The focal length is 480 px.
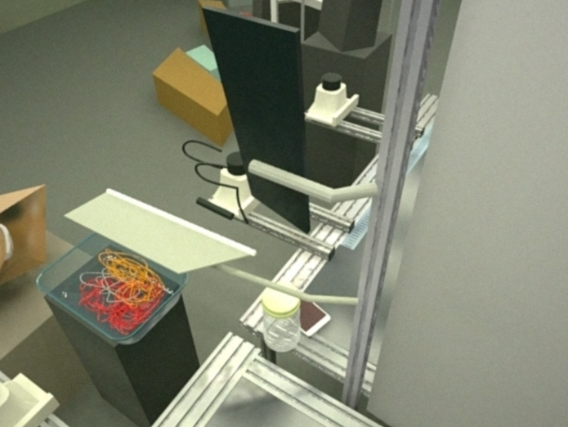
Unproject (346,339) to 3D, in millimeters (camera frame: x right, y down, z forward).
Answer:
(142, 285, 1080)

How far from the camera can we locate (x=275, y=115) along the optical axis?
581 mm

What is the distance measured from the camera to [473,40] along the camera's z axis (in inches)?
18.86

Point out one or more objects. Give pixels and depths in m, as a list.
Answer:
- clear jar [278, 319]: 0.979 m

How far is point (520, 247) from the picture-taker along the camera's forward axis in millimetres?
589

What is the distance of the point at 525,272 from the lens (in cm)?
60.6

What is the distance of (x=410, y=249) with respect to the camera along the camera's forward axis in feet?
2.268

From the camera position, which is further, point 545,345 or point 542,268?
point 545,345

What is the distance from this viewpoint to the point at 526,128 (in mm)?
501

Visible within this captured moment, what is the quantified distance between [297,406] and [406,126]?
667 millimetres

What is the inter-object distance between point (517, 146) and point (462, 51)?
0.119 m

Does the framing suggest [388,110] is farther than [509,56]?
Yes

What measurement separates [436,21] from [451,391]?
0.625m

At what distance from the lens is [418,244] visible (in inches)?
26.66

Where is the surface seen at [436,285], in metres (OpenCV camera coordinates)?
(0.224, 0.105, 0.703)

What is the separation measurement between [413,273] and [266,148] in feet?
0.955

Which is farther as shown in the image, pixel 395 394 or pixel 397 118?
pixel 395 394

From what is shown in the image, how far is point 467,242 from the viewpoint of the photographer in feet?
2.062
